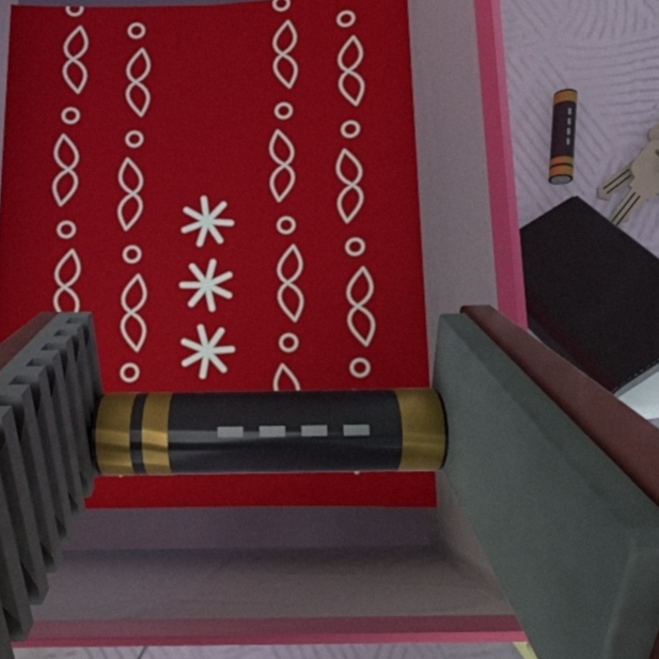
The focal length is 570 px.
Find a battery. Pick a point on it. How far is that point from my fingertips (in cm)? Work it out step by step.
Where the fingertips would meet: pixel (266, 379), depth ≈ 7.4 cm
Battery: pixel (267, 433), depth ≈ 6.8 cm
Forward = object depth − fingertip depth = 6.8 − 7.4 = -0.6 cm
Right of the fingertips ≈ 0.0 cm
Down from the fingertips ≈ 0.6 cm
Straight-line distance = √(forward² + right² + down²) = √((-0.6)² + 0.0² + 0.6²) = 0.8 cm
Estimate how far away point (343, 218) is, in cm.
25.6
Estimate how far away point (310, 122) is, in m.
0.265
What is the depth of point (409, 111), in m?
0.256
